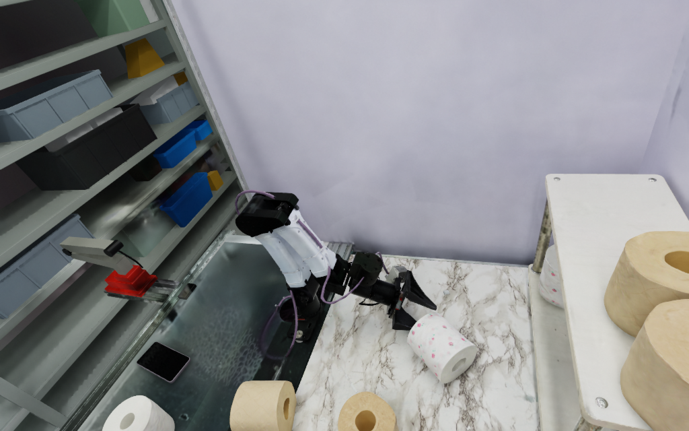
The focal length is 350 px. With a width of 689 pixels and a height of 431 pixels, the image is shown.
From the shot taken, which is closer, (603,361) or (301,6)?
(603,361)

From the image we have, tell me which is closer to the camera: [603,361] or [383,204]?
[603,361]

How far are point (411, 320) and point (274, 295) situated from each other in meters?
0.461

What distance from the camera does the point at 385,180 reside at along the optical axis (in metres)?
1.020

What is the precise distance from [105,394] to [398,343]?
2.683 ft

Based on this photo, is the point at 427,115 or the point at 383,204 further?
the point at 383,204

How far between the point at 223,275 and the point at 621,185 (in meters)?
1.158

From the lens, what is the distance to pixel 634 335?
44.7 cm

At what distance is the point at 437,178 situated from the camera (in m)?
0.962

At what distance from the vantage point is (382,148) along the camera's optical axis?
3.149 ft

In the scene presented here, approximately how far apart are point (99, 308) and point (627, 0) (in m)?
2.500

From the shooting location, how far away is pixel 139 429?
2.465ft

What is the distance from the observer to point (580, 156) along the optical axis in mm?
808

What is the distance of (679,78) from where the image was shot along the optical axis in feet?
2.087

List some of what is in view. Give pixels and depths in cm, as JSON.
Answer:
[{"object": "white flowered paper towel roll", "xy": [429, 341], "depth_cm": 77.7}, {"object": "black phone", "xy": [163, 363], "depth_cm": 98.1}]

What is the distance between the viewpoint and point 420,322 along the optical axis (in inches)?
32.01

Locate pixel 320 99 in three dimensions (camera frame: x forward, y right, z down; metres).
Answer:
(0.929, -0.064, -0.312)

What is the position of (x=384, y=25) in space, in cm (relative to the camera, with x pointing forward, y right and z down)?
(77.2, 8.9, -42.3)
